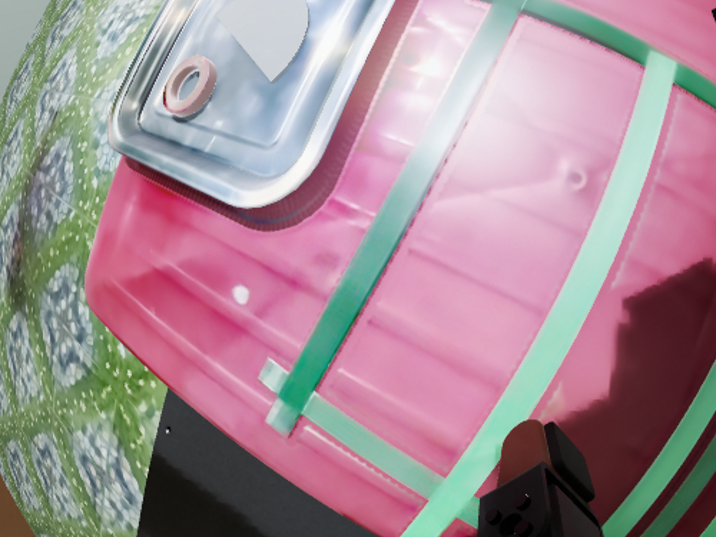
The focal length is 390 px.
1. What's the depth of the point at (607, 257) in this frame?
About 145 mm
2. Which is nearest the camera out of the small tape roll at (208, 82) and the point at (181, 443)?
The small tape roll at (208, 82)
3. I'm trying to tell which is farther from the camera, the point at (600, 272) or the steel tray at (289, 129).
The steel tray at (289, 129)
